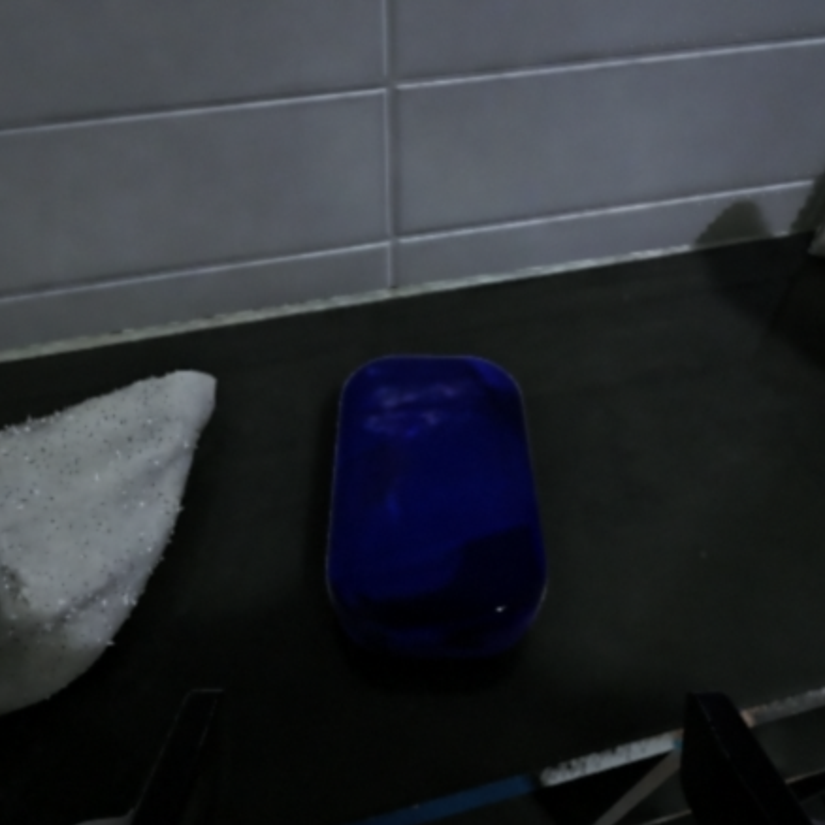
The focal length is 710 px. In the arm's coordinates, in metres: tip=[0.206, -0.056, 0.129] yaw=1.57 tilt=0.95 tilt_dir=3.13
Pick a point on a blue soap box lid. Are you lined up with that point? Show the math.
Blue soap box lid: at (458, 505)
Spot straight below the gripper: (434, 778)
Offset right in the image ≈ 0.009 m
Offset up in the image ≈ 0.071 m
Image right, in the arm's axes = (cos(yaw), sin(yaw)) = (cos(1.57), sin(1.57)) = (0.001, 1.000)
Image up, in the arm's axes = (-sin(yaw), cos(yaw)) = (-1.000, 0.001)
Move = offset right × image right + offset up × image up = 0.009 × (0.001, 1.000) + 0.071 × (-1.000, 0.001) = (-0.071, 0.009) m
New position = tip + move = (0.206, -0.056) + (-0.071, 0.009) = (0.135, -0.047) m
Distance to move = √((-0.071)² + 0.009²) = 0.072 m
Lined up (within 0.02 m)? 0.072 ≥ 0.02, so no
